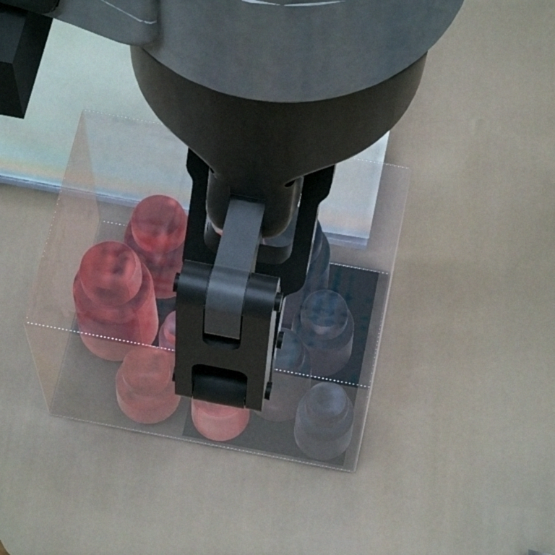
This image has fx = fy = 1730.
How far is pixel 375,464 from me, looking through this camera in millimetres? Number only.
612
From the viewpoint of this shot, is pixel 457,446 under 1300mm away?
yes
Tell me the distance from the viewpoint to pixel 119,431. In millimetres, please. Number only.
615
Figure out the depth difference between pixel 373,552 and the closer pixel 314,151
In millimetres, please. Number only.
185
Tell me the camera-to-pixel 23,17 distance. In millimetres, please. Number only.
387
